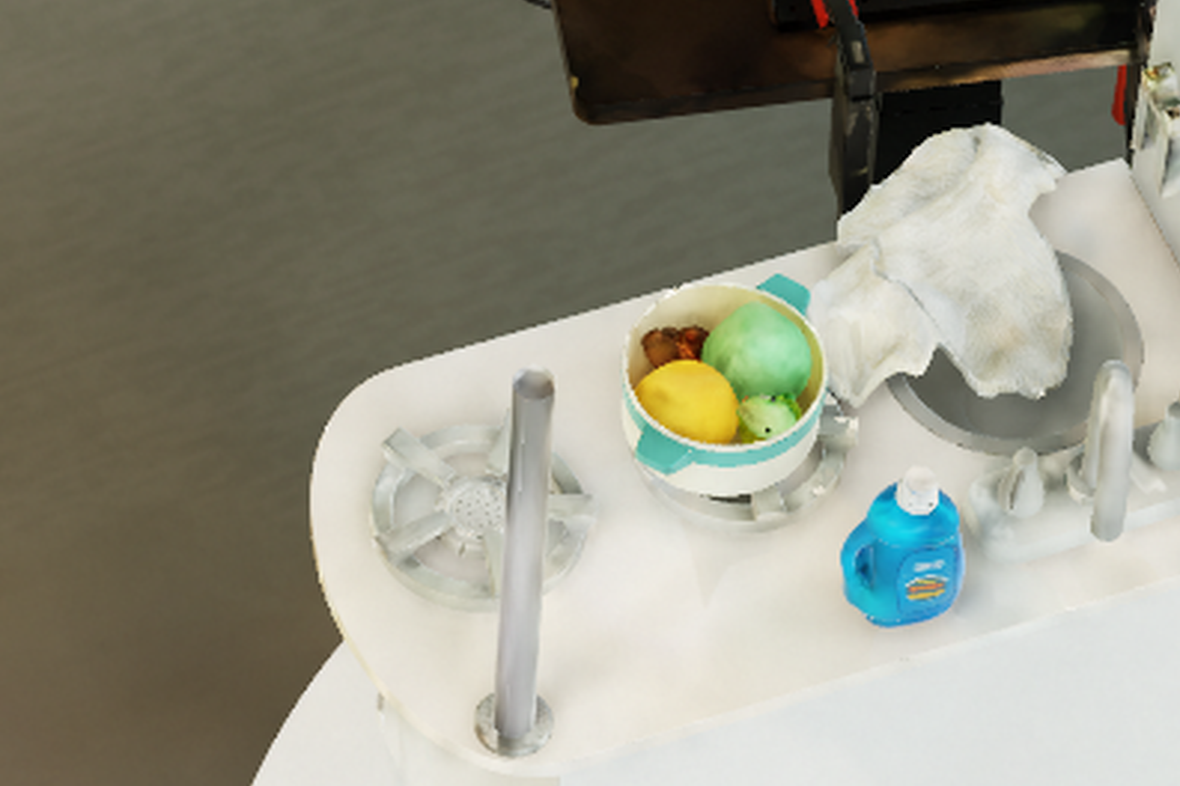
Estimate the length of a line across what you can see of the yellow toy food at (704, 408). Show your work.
Actual size ≈ 6.2 cm
Edge pixels: (649, 372), (735, 429)
Size in the image = √((735 − 649)² + (429 − 372)²) = 103 px
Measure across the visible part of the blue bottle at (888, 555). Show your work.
Actual size ≈ 7.4 cm
Edge pixels: (841, 555), (965, 555)
Size in the image = 965 − 841 = 124 px
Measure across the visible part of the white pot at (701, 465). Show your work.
Actual size ≈ 13.2 cm
Edge pixels: (713, 283), (736, 493)
Size in the image = √((736 − 713)² + (493 − 283)²) = 211 px
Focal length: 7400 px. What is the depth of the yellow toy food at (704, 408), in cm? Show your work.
Distance = focal length × actual size / size in the image = 7400 × 6.2 / 103 = 445.4 cm
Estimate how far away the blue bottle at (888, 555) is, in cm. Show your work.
Distance = focal length × actual size / size in the image = 7400 × 7.4 / 124 = 441.6 cm
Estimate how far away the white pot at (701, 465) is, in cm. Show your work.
Distance = focal length × actual size / size in the image = 7400 × 13.2 / 211 = 462.9 cm
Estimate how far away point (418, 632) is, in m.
4.42
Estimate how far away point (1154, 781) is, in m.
4.63
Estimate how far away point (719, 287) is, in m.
4.48
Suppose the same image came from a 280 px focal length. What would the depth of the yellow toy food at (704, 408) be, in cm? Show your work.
Distance = focal length × actual size / size in the image = 280 × 6.2 / 103 = 16.9 cm
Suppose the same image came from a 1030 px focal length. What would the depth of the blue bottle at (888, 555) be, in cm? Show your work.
Distance = focal length × actual size / size in the image = 1030 × 7.4 / 124 = 61.5 cm
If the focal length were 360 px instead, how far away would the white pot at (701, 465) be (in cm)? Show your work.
Distance = focal length × actual size / size in the image = 360 × 13.2 / 211 = 22.5 cm
